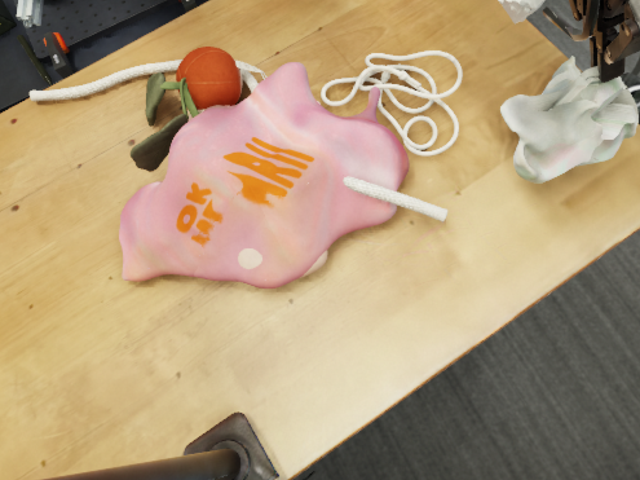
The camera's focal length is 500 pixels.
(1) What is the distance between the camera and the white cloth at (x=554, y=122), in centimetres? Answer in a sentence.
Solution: Along the camera's viewing axis, the white cloth at (x=554, y=122) is 46.6 cm out.
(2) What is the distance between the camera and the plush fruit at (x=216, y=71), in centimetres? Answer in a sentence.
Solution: Along the camera's viewing axis, the plush fruit at (x=216, y=71) is 59.1 cm out.
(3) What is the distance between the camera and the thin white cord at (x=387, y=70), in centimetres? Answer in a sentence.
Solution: Along the camera's viewing axis, the thin white cord at (x=387, y=70) is 60.4 cm out.
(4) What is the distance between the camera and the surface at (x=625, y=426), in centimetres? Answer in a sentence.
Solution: Along the camera's viewing axis, the surface at (x=625, y=426) is 120.9 cm out.
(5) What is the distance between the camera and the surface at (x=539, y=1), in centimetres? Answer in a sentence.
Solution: Along the camera's viewing axis, the surface at (x=539, y=1) is 28.7 cm out.
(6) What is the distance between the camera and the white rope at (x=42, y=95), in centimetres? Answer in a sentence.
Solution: Along the camera's viewing axis, the white rope at (x=42, y=95) is 69.6 cm out.
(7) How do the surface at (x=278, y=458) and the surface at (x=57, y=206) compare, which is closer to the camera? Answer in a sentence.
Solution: Of the surface at (x=278, y=458) and the surface at (x=57, y=206), the one in front from the camera's view is the surface at (x=278, y=458).
